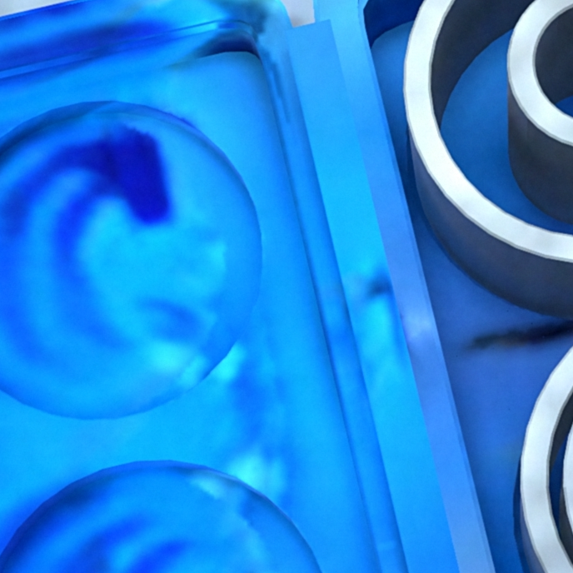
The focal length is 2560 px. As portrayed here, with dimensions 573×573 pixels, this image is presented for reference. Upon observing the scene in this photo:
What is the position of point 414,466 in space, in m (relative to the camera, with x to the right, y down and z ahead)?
(0.026, 0.037, 0.519)

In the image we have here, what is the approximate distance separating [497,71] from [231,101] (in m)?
0.06

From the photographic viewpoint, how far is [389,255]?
0.53m

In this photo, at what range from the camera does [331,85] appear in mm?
539

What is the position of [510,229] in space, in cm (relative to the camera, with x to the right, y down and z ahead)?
(4.5, -1.1, 51.1)

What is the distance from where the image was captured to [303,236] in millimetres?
545

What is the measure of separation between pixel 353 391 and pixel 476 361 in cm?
3.3

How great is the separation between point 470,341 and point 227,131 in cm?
7.2

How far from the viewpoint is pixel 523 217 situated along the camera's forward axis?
22.20 inches

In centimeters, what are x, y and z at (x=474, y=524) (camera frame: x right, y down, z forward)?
(3.8, 4.8, 51.5)

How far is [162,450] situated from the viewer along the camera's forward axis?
552mm

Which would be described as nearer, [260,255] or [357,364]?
[357,364]

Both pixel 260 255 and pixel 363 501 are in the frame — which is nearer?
pixel 363 501

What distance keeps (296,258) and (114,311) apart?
0.04 meters

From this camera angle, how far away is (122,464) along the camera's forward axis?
0.55 m

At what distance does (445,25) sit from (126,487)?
0.405ft

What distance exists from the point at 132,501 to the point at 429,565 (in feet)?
0.26

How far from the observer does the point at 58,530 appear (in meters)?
0.56

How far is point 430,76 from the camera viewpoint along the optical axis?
1.706 feet

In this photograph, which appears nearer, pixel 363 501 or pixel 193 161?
pixel 363 501

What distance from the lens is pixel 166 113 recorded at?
571 millimetres
